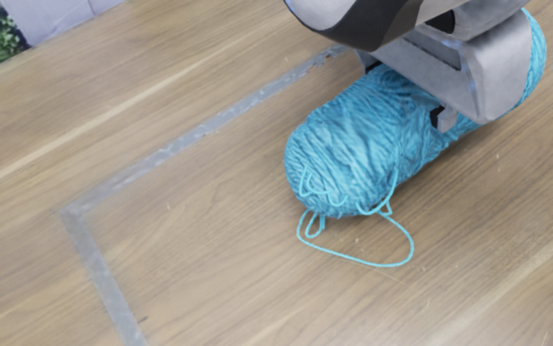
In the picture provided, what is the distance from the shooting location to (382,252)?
1.727ft

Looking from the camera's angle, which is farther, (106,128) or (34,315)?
(106,128)

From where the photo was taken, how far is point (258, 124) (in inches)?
24.32

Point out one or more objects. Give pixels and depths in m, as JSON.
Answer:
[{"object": "loose yarn", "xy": [405, 231], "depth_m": 0.532}]

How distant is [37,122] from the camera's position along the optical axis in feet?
2.105

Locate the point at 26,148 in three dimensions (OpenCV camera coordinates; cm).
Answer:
(-31.4, -3.1, 62.3)

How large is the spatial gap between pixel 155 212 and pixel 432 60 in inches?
13.69

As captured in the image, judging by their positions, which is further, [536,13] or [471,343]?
[536,13]

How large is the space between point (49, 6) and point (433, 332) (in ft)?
2.097

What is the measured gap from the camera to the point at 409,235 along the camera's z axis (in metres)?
0.530

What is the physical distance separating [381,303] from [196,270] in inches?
7.69

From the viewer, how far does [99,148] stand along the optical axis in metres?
0.615

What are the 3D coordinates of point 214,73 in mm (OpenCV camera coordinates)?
(-82, -132, 662)

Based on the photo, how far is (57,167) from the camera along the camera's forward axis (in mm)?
605

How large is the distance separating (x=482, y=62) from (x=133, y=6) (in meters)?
0.570

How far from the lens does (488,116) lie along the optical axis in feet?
1.142

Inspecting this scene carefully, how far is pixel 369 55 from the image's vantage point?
0.471 metres

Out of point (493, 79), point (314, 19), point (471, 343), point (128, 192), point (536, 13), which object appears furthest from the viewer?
point (536, 13)
